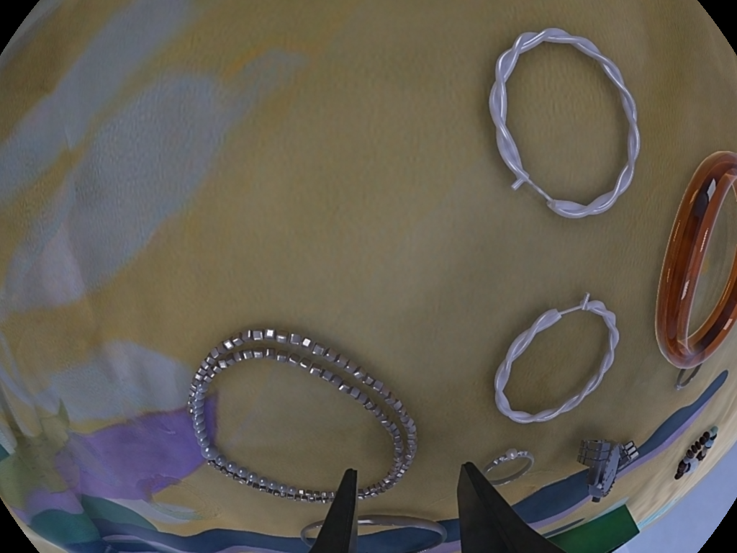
* **direct distance the spot at (365, 394)–the thin silver bangle at (371, 522):** 3 inches.
* **estimated depth of the silver ring at (523, 453):** 3 inches.
* **the silver beaded jewellery at (211, 451) depth from viewpoint:** 3 inches.
* **the thin silver bangle at (371, 522) z distance from camera:** 3 inches.
